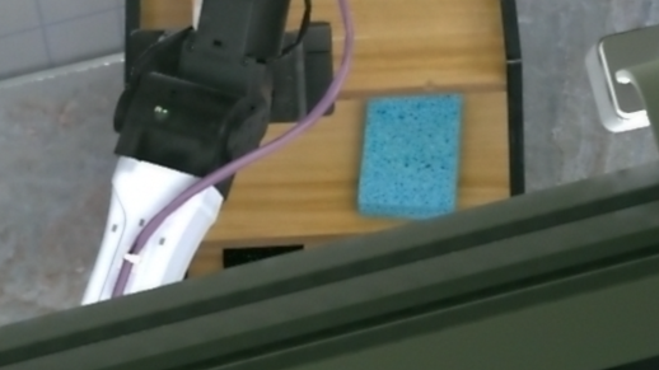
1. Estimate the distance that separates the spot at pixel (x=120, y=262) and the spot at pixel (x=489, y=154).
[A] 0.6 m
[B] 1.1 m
[A]
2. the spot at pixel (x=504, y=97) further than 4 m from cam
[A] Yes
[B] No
[B]
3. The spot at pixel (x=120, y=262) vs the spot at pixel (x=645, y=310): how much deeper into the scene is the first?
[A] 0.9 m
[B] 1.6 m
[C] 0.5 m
[C]
